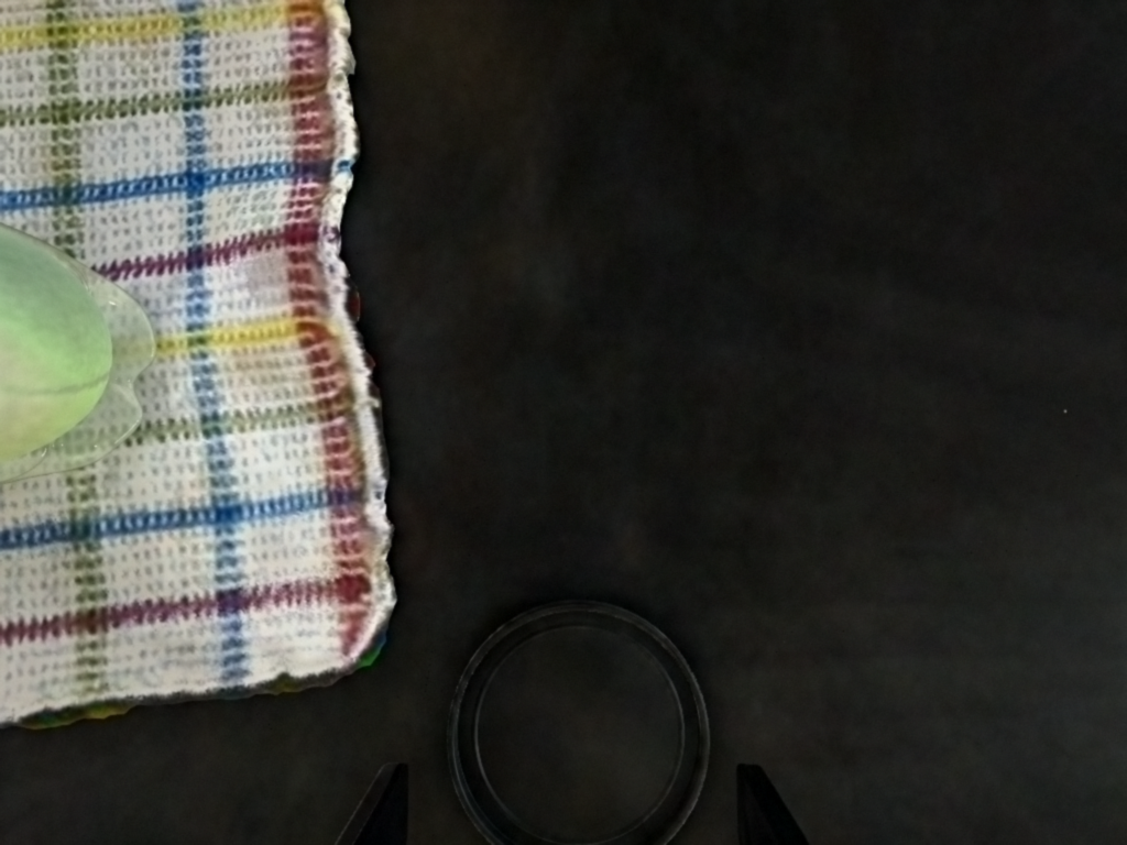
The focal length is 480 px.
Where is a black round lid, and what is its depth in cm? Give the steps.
Location: (560, 684)
Opposite edges: (448, 722), (708, 722)
Span in the image = 708 − 448 = 260 px
Actual span ≈ 8.1 cm
Distance from the camera = focal length × actual span / span in the image = 480 × 8.1 / 260 = 15.0 cm
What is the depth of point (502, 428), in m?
0.161
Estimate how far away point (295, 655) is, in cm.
15.4
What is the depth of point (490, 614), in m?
0.156
